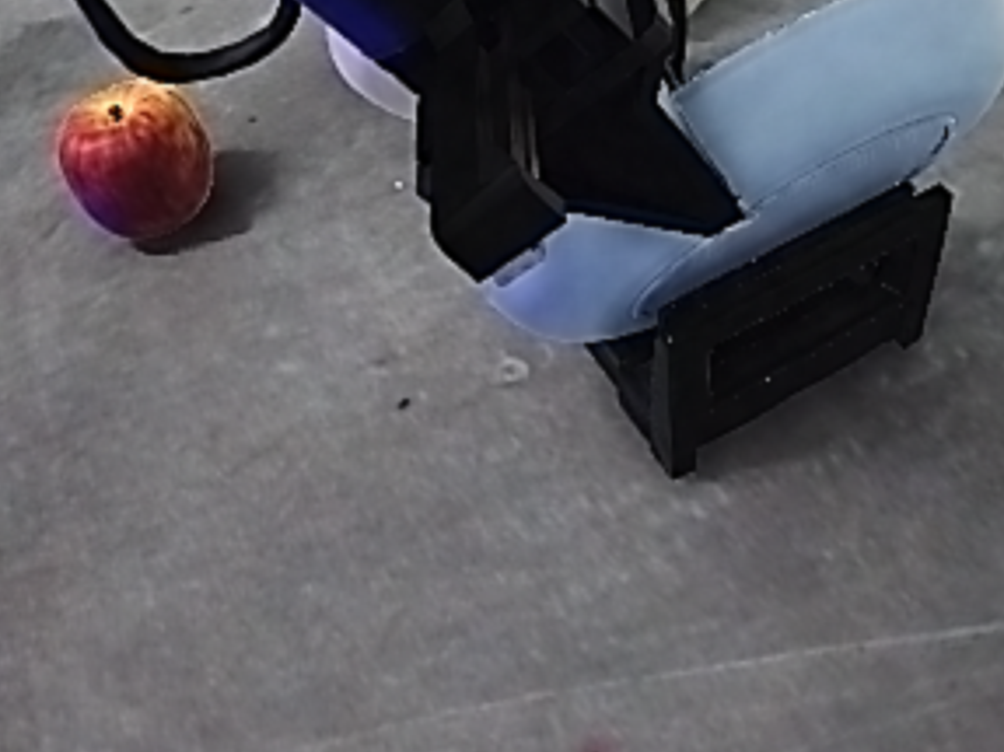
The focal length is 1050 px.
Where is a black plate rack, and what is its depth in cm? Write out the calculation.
Position in the image: (736, 341)
Opposite edges: (626, 414), (940, 253)
Size in the image = √((940 - 626)² + (414 - 253)²) = 353 px
Physical size ≈ 12.7 cm
Depth = focal length × physical size / size in the image = 1050 × 12.7 / 353 = 37.8 cm
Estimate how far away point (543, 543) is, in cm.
35.0
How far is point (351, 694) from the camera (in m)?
0.317
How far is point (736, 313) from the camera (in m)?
0.313
